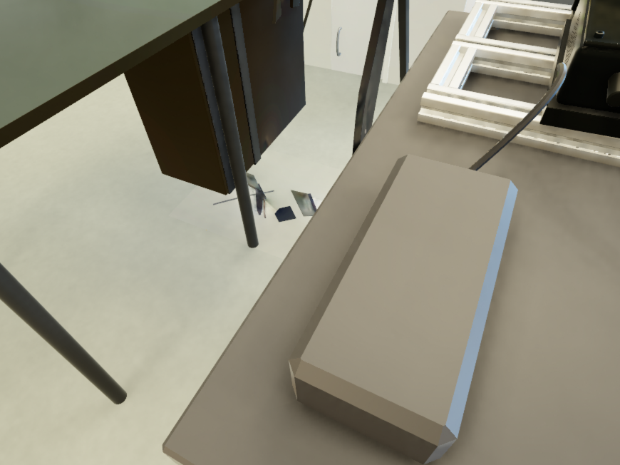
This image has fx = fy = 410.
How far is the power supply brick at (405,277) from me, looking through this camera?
17.1 cm

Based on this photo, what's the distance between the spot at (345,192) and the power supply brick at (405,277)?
9.8 cm

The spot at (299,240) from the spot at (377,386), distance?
10.7 cm

